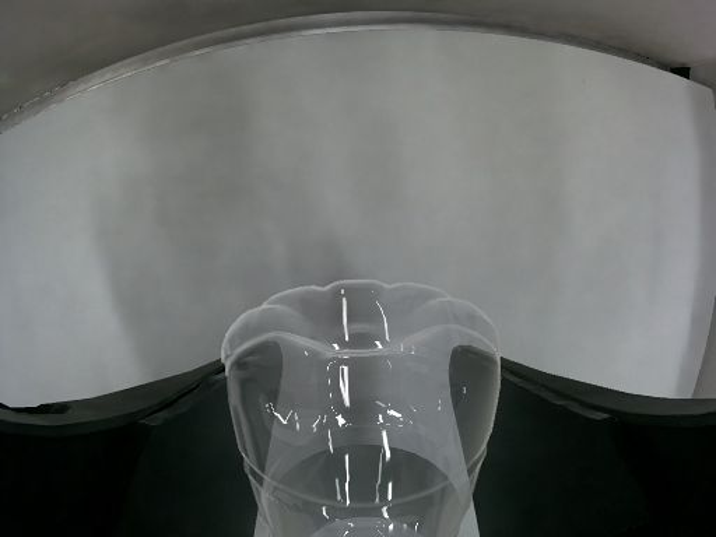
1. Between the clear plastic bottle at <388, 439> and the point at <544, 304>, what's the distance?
170 mm
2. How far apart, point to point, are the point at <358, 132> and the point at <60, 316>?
174 mm
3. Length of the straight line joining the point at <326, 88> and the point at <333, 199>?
49 mm
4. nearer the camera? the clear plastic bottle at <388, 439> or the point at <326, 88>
The clear plastic bottle at <388, 439>
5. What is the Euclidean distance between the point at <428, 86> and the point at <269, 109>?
73 mm
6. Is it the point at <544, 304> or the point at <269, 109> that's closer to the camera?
The point at <269, 109>
